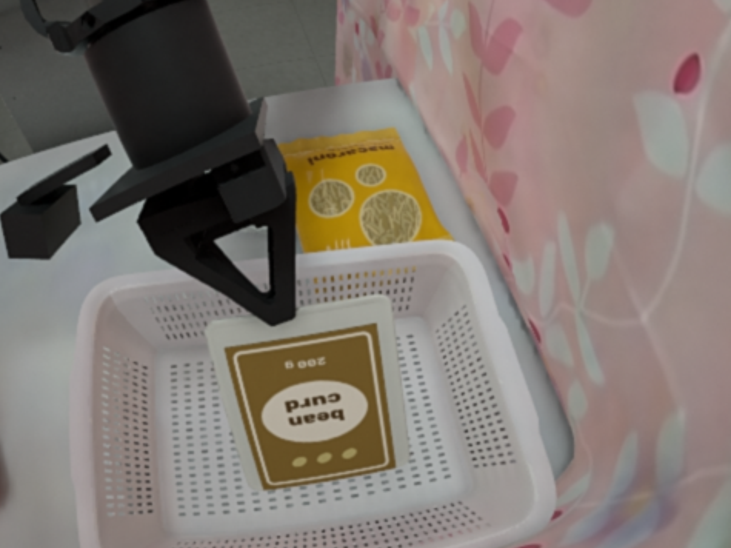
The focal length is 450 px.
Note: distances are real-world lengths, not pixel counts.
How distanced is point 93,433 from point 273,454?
0.16m

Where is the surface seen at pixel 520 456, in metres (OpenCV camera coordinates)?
(0.116, 0.139, 0.308)

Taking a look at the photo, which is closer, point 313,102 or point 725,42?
point 725,42

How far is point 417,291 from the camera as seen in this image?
1.391 feet

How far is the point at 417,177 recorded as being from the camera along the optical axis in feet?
1.70

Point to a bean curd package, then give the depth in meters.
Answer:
(287,411), 0.237 meters

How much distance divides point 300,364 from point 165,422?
242 mm

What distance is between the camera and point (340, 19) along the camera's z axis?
34.99 inches

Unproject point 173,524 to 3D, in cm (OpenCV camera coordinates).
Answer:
(-17.3, 23.3, 34.3)

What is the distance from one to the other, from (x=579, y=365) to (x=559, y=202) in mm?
143

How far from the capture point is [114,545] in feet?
0.85

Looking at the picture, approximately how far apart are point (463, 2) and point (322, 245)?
0.932ft

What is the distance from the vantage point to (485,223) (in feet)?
1.67

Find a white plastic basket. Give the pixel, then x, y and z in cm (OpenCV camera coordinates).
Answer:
(510, 499), at (11.4, 18.1, 31.5)

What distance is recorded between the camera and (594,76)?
234 mm

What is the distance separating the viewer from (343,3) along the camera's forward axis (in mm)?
835

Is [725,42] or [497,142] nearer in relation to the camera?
[725,42]

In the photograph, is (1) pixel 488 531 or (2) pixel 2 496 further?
(2) pixel 2 496

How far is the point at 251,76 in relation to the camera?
1.75m
